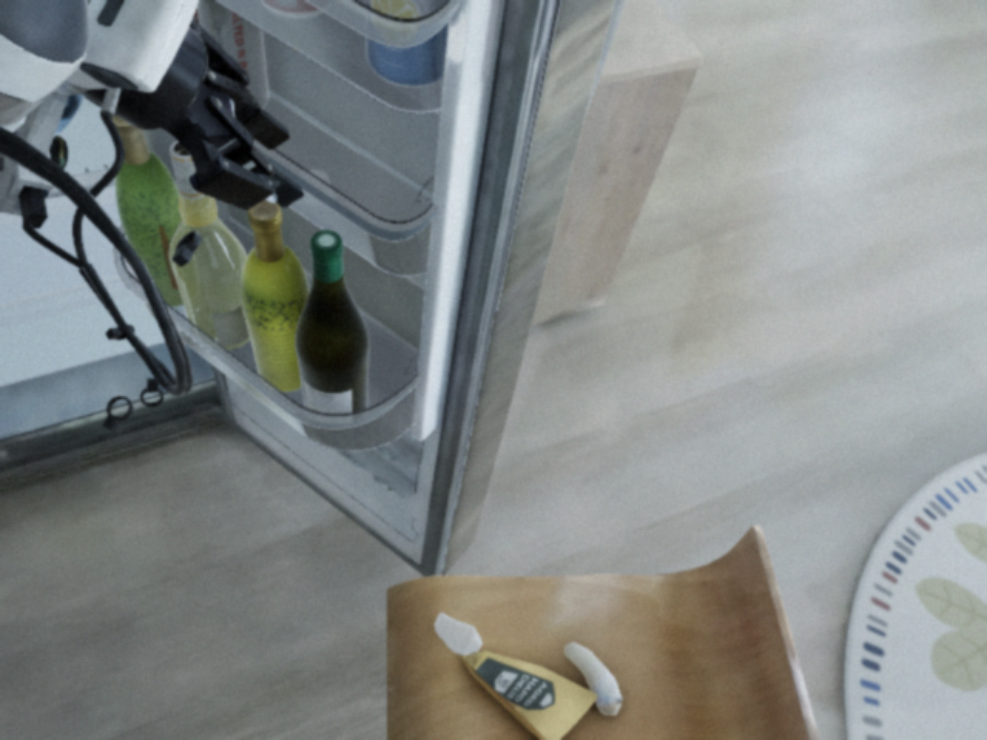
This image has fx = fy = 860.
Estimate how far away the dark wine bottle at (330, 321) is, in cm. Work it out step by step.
Physical size ≈ 6.5 cm
Edge pixels: (298, 321), (365, 321)
Size in the image = 365 − 298 = 67 px
Depth = focal length × physical size / size in the image = 860 × 6.5 / 67 = 83.4 cm
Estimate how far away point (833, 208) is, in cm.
227.9
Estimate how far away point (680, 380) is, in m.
1.880
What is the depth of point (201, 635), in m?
1.433
